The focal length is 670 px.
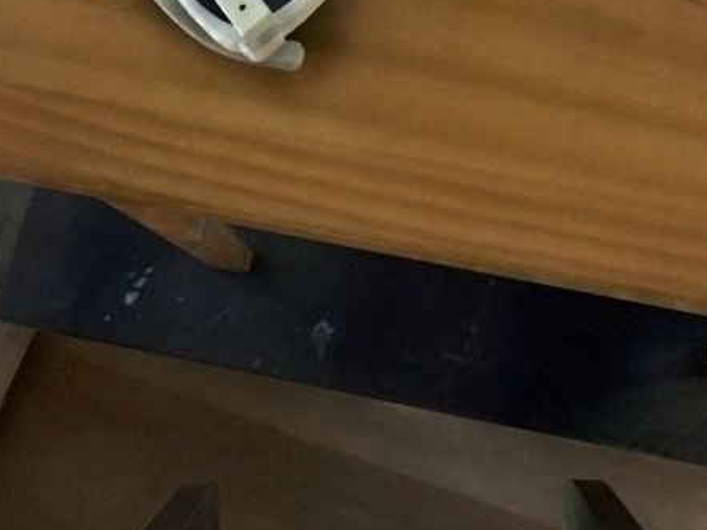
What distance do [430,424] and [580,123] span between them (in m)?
0.948

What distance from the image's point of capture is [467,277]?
713mm

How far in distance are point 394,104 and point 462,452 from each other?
963 millimetres

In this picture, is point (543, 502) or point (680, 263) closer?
point (680, 263)

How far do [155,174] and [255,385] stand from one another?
3.119ft

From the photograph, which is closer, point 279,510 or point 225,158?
point 225,158

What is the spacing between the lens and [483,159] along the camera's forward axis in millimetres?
183

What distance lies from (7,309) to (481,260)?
69.3 centimetres

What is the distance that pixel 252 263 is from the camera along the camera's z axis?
2.398 ft

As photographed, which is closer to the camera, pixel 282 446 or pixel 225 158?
pixel 225 158

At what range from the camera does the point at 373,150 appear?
18.5 centimetres

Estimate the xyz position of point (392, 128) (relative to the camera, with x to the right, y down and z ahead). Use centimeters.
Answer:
(1.1, -3.8, 18.6)

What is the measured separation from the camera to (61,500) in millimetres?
1102

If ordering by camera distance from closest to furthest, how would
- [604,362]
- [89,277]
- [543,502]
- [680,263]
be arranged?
1. [680,263]
2. [604,362]
3. [89,277]
4. [543,502]

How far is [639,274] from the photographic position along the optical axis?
17.5 cm

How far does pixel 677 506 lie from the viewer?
1037mm

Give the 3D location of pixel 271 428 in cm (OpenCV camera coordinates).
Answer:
(-13.0, 26.1, 109.7)

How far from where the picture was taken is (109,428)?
1.114 m

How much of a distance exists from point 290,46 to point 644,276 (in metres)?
0.116

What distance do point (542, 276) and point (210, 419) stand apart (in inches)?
39.29

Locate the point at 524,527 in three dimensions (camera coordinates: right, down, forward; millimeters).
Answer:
(267, 408, 1048)

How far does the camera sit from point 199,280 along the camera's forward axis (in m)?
0.732

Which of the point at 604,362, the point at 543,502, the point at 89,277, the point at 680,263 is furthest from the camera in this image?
the point at 543,502
